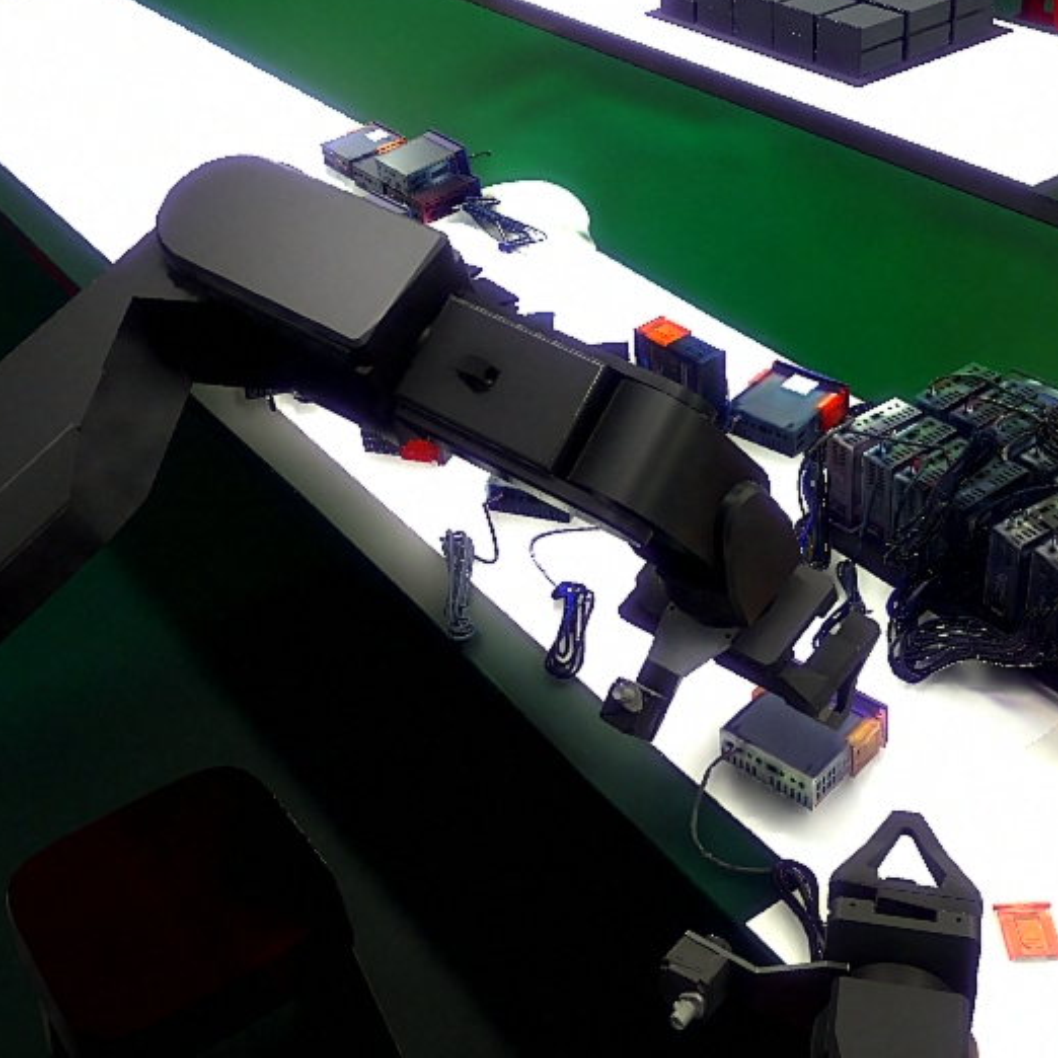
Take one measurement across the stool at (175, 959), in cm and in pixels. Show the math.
Physical size ≈ 26.0 cm
Endpoints: (40, 1009), (342, 898)
Apparent size = sqrt((342 - 40)^2 + (1009 - 898)^2) = 322 px
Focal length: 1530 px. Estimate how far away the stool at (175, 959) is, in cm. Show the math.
Depth = focal length * physical size / apparent size = 1530 * 26.0 / 322 = 123.5 cm
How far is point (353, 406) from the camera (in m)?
0.82
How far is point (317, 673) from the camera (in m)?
2.23
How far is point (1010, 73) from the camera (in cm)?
193.5
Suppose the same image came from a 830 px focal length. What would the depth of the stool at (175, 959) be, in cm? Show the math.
Depth = focal length * physical size / apparent size = 830 * 26.0 / 322 = 67.0 cm
